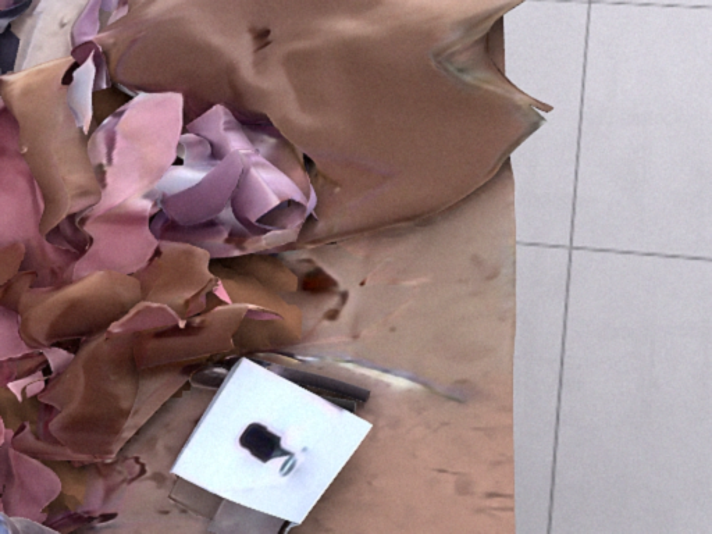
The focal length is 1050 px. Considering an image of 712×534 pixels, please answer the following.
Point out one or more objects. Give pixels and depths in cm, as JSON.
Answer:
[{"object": "curved tan-brown scrap", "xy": [67, 157], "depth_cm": 95.1}, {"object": "twisted brown scrap", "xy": [74, 306], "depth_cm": 90.9}, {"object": "long pink scrap", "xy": [136, 162], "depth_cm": 98.5}, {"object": "white box", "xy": [271, 442], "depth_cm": 86.6}, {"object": "rolled lilac scrap", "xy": [237, 160], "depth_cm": 96.6}]

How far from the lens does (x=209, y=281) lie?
91.8 centimetres

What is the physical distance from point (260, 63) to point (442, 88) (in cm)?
17.5

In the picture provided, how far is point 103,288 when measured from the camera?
36.04 inches

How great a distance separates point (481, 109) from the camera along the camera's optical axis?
39.53 inches

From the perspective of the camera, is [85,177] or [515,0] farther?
[515,0]

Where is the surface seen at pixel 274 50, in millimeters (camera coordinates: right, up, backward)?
(-78, 206, -1003)

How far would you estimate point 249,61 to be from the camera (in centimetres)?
99.8

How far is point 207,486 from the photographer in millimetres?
853

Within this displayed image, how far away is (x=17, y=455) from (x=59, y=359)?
90 mm

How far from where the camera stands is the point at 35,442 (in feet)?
2.930

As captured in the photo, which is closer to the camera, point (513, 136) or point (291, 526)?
point (291, 526)

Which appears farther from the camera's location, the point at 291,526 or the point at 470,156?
the point at 470,156

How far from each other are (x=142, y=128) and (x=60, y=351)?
0.733 feet

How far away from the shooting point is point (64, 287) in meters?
0.943

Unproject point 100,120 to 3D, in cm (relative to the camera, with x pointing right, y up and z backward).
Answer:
(-24.5, 14.1, -100.9)

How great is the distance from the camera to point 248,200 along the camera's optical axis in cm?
95.2

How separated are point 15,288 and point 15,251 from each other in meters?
0.044
